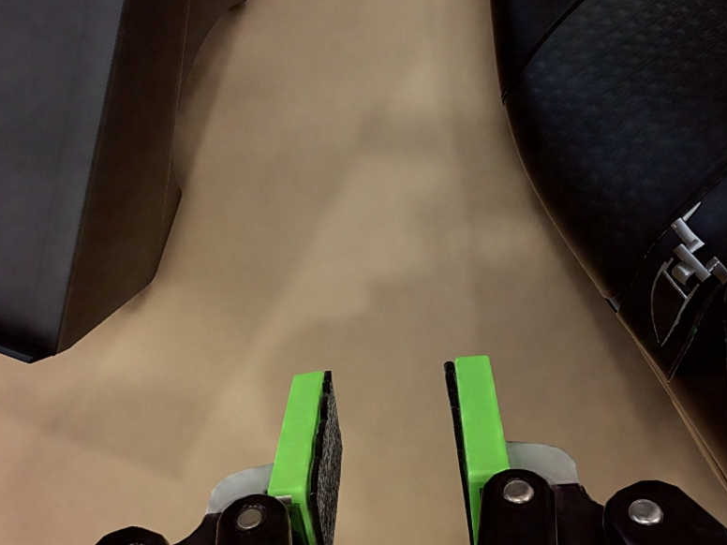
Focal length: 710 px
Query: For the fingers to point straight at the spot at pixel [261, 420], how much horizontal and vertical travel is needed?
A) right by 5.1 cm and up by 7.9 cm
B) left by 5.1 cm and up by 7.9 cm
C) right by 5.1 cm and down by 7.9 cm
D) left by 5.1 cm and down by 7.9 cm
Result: D
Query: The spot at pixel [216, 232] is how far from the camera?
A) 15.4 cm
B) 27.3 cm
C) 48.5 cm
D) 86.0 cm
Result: B
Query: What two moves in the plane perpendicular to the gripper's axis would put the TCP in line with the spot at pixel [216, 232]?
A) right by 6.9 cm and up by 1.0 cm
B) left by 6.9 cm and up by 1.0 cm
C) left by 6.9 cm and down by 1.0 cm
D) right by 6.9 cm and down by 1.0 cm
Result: C
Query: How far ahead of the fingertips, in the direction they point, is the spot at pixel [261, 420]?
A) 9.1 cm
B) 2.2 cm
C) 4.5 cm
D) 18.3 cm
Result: A
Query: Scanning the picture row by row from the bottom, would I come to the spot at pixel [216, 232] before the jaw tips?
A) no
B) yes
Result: A
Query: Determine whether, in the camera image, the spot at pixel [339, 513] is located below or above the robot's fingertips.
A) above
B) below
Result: B
